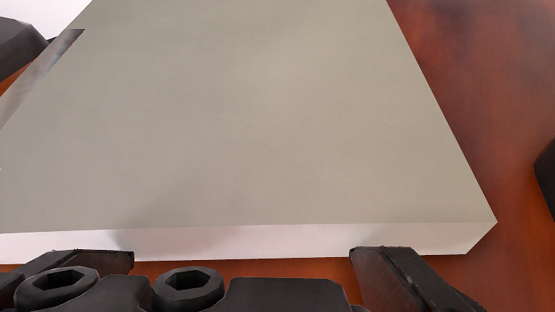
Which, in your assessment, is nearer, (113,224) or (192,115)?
(113,224)

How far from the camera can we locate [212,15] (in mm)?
175

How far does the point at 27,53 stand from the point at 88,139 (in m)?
0.175

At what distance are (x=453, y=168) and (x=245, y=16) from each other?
0.124m

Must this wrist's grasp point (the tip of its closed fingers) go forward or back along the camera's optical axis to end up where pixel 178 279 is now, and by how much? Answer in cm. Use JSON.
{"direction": "back", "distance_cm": 8.0}

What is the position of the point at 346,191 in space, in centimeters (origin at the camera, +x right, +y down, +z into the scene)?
(2.1, 1.1, 10.2)

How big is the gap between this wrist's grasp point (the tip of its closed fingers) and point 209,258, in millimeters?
12

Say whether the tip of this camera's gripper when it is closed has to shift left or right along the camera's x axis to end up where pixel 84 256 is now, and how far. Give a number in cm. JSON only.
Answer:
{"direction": "left", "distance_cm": 3.4}

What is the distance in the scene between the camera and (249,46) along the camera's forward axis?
0.509 ft

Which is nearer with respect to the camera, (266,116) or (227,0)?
(266,116)

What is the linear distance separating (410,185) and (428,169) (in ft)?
0.033

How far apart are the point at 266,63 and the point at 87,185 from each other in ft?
0.275

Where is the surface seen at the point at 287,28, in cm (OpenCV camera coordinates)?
(0.5, -6.3, 16.6)

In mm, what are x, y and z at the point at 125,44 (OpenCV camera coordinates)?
(-70, -51, 156)

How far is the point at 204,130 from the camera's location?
0.391ft

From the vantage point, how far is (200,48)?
15.4cm

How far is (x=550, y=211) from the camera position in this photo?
0.121 m

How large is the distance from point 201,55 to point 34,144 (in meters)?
0.073

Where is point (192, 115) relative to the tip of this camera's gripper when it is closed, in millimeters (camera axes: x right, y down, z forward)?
(-20, -46, 18)

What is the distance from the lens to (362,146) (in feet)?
0.374

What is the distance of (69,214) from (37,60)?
0.088 metres

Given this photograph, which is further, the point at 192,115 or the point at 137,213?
the point at 192,115

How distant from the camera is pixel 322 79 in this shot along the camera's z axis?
139 millimetres

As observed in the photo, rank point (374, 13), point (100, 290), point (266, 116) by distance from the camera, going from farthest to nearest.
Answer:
1. point (374, 13)
2. point (266, 116)
3. point (100, 290)

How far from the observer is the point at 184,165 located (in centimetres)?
10.9

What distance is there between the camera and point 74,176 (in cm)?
10.7

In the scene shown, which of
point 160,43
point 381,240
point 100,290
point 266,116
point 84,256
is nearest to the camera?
point 100,290
